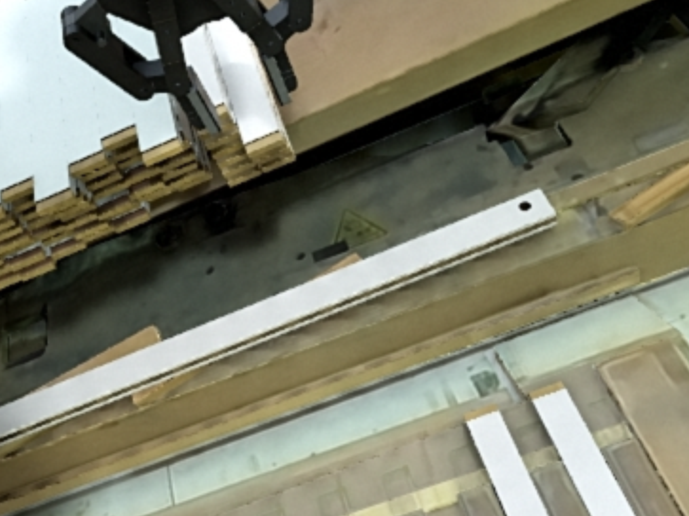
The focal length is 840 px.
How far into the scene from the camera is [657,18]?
71.8 centimetres

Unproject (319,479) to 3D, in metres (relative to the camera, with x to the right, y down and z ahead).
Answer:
(-0.020, 0.154, 0.608)

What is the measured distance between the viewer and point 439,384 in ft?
2.13

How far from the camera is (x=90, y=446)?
61.8cm

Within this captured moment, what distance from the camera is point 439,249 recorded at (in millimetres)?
578

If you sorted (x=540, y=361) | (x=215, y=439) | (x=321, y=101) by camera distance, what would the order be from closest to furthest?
(x=321, y=101), (x=540, y=361), (x=215, y=439)

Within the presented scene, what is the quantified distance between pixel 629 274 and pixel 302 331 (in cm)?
22.6

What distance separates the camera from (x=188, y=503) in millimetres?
643

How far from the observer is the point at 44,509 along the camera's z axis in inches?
26.34

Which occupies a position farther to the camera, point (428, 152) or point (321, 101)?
point (428, 152)

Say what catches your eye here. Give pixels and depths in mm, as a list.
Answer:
- white slat [260, 133]: 497 mm
- white side rail [380, 281]: 575 mm

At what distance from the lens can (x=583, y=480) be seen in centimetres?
55.7

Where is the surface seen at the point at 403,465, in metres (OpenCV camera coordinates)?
(0.037, 0.141, 0.600)

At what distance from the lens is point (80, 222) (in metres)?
0.53

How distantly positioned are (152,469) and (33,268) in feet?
0.70

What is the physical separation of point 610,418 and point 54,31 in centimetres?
46.5

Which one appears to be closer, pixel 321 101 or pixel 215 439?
pixel 321 101

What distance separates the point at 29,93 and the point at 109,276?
0.705 feet
